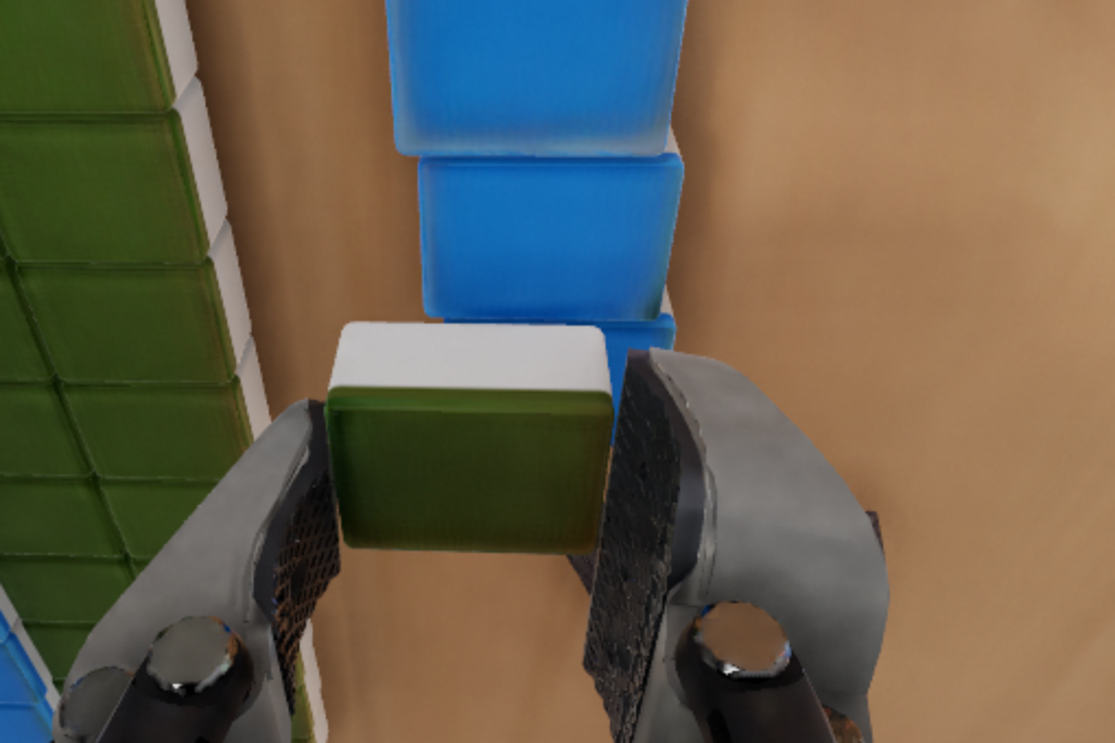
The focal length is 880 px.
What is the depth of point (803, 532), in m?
0.081
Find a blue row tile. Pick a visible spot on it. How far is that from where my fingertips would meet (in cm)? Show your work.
Where the fingertips would meet: pixel (472, 419), depth ≈ 13.1 cm
Blue row tile: pixel (475, 22), depth ≈ 12.6 cm
Ahead = object depth - fingertip depth = 12.6 - 13.1 = -0.5 cm
Right of the fingertips ≈ 0.0 cm
Down from the fingertips ≈ -5.7 cm
Distance = √(ahead² + right² + down²) = √((-0.5)² + 0.0² + (-5.7)²) = 5.7 cm
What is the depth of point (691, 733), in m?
0.077
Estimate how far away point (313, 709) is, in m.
0.269
